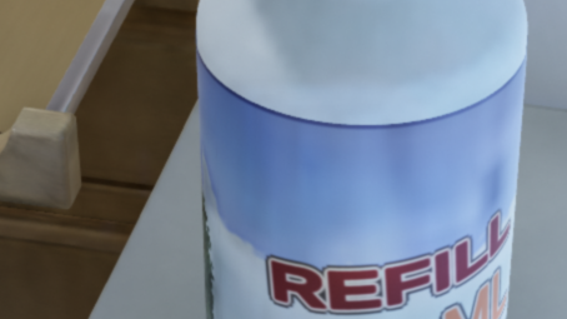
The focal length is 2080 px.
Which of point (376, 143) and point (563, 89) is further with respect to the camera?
point (563, 89)

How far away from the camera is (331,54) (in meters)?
0.505

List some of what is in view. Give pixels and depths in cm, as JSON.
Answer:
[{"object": "white spray bottle", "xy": [391, 182], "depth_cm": 51.8}]

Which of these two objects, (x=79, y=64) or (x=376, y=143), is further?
(x=79, y=64)

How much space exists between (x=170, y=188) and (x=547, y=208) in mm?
131

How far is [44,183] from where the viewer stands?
2.886ft

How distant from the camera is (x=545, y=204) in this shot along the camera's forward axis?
0.721m

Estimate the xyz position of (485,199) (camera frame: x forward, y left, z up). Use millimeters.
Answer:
(538, -52, -10)

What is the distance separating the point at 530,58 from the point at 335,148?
0.858ft

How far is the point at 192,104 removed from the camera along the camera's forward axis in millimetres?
1097

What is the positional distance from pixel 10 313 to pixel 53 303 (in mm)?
29

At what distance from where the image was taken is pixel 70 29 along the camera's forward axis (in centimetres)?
96.0

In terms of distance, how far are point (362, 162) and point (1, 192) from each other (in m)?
0.399

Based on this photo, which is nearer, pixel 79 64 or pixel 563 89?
pixel 563 89

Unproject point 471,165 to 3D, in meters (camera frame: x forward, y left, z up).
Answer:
(0.526, -0.048, -0.002)

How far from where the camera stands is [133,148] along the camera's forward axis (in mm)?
1124

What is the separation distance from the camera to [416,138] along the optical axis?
1.678 feet

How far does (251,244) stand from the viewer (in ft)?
1.781
